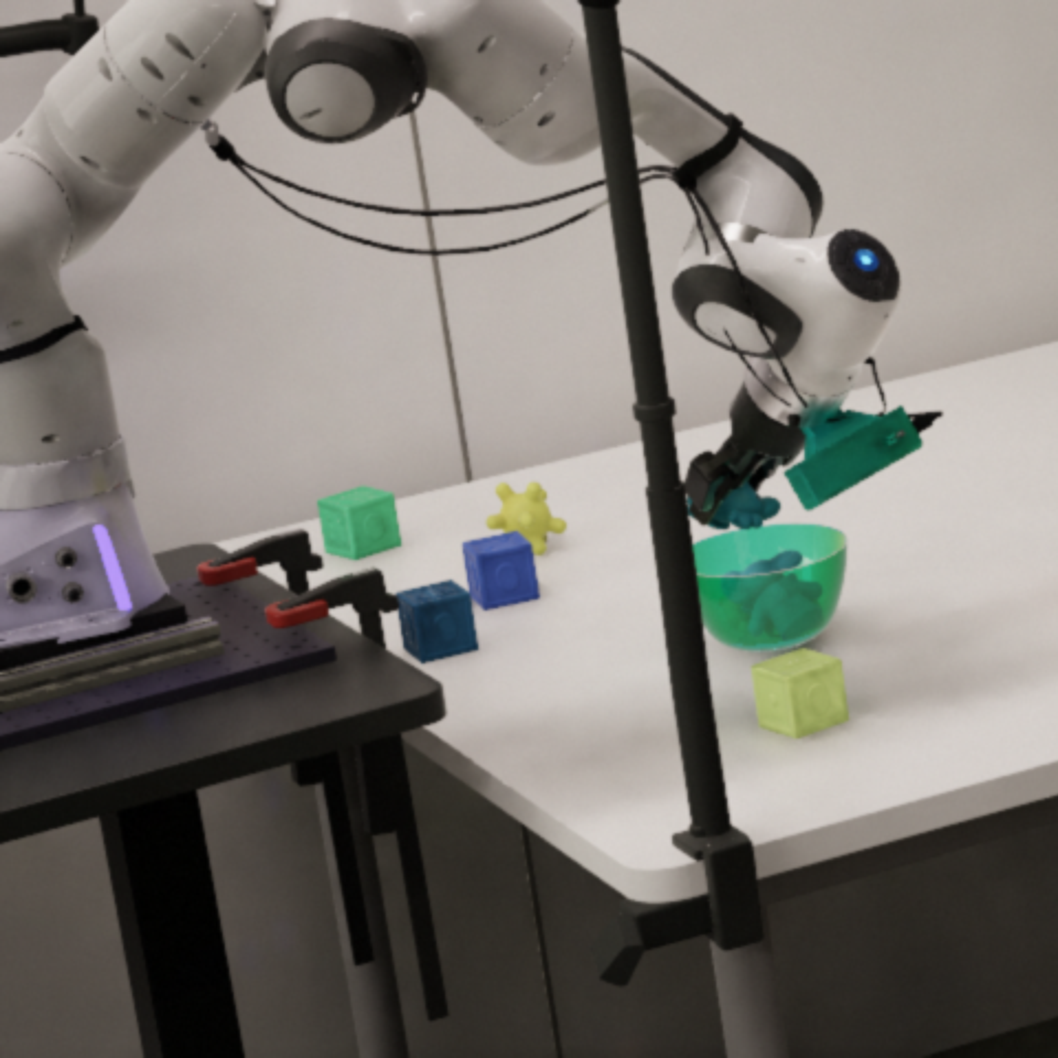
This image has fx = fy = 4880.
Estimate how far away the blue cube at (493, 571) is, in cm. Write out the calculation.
Physical size: about 6.5 cm
Edges: (467, 577), (535, 563)
Size in pixels = sqrt((535 - 467)^2 + (577 - 563)^2) = 69 px
Depth = focal length * physical size / size in pixels = 4880 * 6.5 / 69 = 459.7 cm
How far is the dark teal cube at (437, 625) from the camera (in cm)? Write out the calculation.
Physical size: about 7.0 cm
Edges: (429, 584), (444, 658)
Size in pixels = sqrt((444 - 429)^2 + (658 - 584)^2) = 76 px
Depth = focal length * physical size / size in pixels = 4880 * 7.0 / 76 = 449.5 cm
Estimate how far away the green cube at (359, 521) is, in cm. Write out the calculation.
Physical size: about 7.4 cm
Edges: (322, 528), (396, 516)
Size in pixels = sqrt((396 - 322)^2 + (528 - 516)^2) = 75 px
Depth = focal length * physical size / size in pixels = 4880 * 7.4 / 75 = 481.5 cm
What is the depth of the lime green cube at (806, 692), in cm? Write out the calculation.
Physical size: about 7.3 cm
Edges: (756, 699), (843, 687)
Size in pixels = sqrt((843 - 756)^2 + (699 - 687)^2) = 88 px
Depth = focal length * physical size / size in pixels = 4880 * 7.3 / 88 = 404.8 cm
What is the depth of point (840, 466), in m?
4.068
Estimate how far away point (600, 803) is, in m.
3.866
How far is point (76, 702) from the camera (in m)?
3.925
